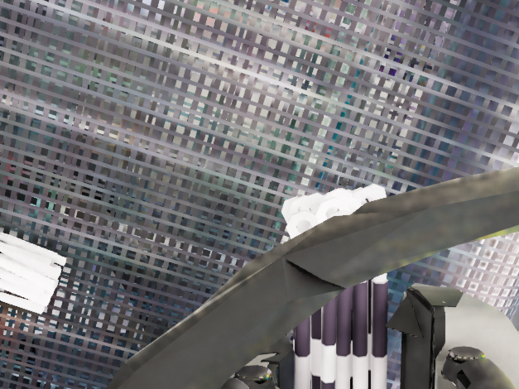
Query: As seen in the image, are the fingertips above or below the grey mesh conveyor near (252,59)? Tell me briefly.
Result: In the image, the fingertips are below the grey mesh conveyor near (252,59).
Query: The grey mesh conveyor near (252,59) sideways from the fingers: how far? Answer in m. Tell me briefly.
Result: Approximately 0.030m left.
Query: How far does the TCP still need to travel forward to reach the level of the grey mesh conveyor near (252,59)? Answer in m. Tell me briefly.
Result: Around 0.059m forward.
